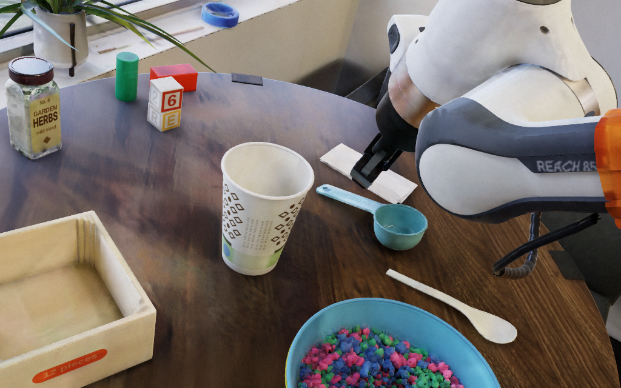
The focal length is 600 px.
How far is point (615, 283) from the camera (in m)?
1.76
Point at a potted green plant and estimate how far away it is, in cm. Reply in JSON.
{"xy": [50, 22], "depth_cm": 111.1}
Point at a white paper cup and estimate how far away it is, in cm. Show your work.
Pixel: (278, 174)
Endpoints: (267, 142), (268, 272)
Span in pixels = √((268 - 267)² + (272 - 142)²) = 130 px
Actual span ≈ 13.1 cm
Depth = focal length · actual span / span in pixels = 600 · 13.1 / 130 = 60.5 cm
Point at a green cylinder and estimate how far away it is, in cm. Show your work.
Pixel: (124, 60)
Endpoints: (126, 101), (127, 52)
Span in pixels = √((127 - 126)² + (101 - 52)²) = 49 px
Actual span ≈ 6.5 cm
Depth = focal length · actual span / span in pixels = 600 · 6.5 / 49 = 79.6 cm
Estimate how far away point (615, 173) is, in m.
0.36
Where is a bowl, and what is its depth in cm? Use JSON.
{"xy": [413, 318], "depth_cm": 53.1}
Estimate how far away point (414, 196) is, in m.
0.79
